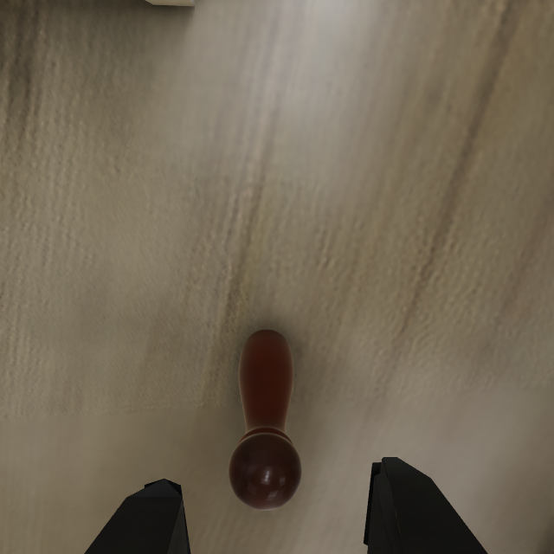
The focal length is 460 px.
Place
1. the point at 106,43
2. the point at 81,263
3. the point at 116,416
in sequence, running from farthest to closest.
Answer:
the point at 116,416 → the point at 81,263 → the point at 106,43

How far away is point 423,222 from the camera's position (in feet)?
0.515

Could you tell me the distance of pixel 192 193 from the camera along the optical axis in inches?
6.01

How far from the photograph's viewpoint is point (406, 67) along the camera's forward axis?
141 millimetres

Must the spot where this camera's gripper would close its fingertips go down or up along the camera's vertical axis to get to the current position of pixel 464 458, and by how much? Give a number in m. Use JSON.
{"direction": "down", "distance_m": 0.024}

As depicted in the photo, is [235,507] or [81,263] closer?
[81,263]

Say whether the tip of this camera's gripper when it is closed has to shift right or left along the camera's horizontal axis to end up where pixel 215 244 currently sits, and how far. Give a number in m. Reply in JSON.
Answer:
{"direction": "left", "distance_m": 0.021}

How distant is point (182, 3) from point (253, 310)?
9.9 cm

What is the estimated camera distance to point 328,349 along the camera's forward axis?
0.172 meters

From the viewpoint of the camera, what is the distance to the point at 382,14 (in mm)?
137

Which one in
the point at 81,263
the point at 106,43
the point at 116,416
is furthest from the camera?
the point at 116,416

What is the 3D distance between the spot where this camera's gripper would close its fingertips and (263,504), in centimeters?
0.7

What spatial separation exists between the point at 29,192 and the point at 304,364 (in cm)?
11.3

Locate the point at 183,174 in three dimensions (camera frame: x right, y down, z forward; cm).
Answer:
(-3.1, -3.4, 15.1)

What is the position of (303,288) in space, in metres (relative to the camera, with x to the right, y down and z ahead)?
(0.009, 0.004, 0.164)

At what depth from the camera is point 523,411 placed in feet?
0.598

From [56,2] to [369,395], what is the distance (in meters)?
0.168

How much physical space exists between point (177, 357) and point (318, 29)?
0.121 m

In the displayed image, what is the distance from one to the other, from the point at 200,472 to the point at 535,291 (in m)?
0.148

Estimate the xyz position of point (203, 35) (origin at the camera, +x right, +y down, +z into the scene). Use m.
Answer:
(-0.022, -0.073, 0.138)

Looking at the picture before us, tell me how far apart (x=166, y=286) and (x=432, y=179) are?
0.323 feet

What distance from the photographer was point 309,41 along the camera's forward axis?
0.139 m

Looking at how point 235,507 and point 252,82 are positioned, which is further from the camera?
point 235,507

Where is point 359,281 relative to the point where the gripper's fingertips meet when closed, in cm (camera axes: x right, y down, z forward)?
(2.9, -4.9, 6.5)

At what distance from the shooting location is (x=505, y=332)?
0.561ft

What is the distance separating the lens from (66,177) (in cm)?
15.0

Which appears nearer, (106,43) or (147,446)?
(106,43)
